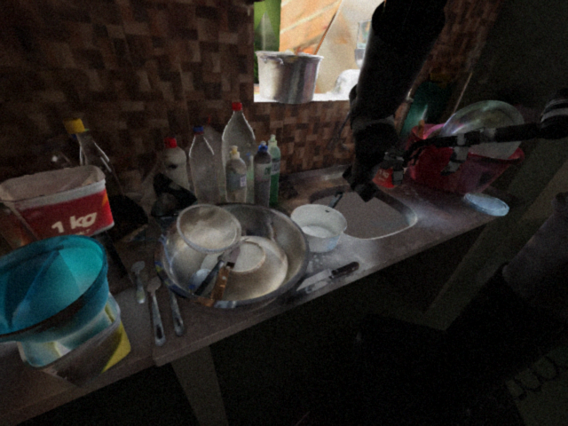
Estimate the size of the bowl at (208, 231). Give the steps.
Physical span ≈ 15.6 cm
Edges: (177, 228), (241, 228)
Apparent span = 241 − 177 = 64 px
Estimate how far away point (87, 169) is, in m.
0.49
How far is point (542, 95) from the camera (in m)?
0.99
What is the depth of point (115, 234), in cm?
64.6
